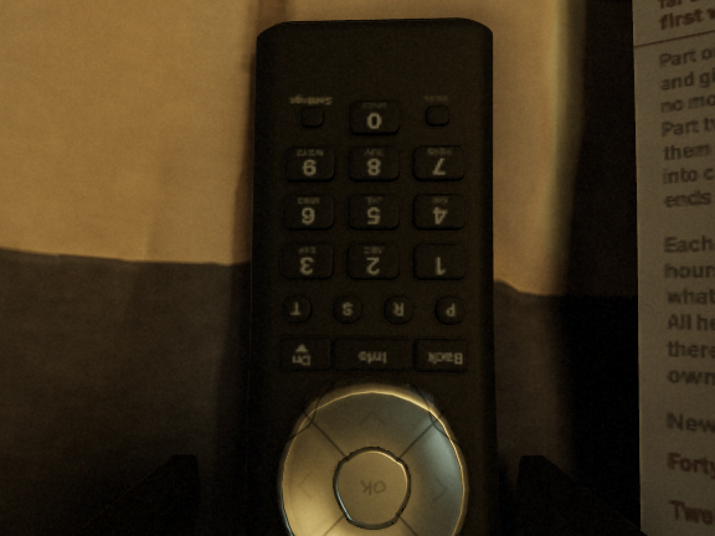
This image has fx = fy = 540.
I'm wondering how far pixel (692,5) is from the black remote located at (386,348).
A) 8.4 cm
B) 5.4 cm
A)
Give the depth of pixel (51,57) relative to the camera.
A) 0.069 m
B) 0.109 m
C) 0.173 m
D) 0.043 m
B)
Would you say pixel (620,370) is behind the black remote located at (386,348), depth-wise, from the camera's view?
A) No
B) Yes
B)
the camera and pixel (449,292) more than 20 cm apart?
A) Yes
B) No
B)
